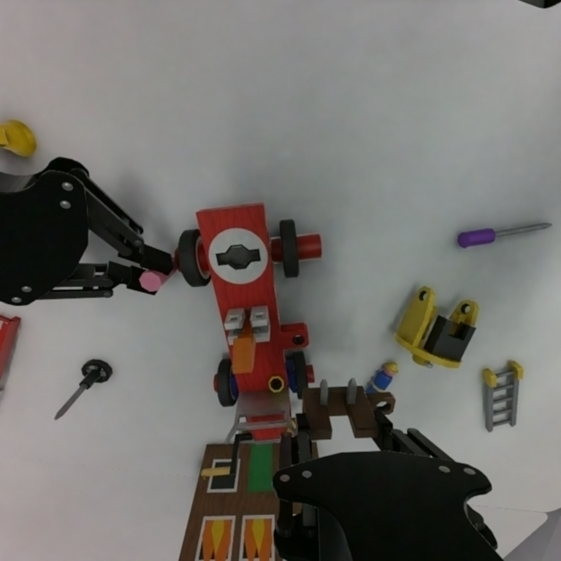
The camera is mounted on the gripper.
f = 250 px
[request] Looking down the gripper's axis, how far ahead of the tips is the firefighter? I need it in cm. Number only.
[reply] 10.8
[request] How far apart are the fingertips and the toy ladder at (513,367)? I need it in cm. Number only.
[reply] 25.4
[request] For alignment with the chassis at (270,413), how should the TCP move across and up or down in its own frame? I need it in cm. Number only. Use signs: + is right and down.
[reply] -4.9, 1.2
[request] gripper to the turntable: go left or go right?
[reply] right
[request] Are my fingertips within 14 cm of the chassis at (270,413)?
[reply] Yes
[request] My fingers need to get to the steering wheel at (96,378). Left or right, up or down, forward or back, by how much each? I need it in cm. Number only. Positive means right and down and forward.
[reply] -24.0, -0.5, 10.3
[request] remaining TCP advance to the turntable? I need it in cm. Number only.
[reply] 3.6
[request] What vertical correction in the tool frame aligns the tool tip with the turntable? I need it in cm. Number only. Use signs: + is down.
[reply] -5.7
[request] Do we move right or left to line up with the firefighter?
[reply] right
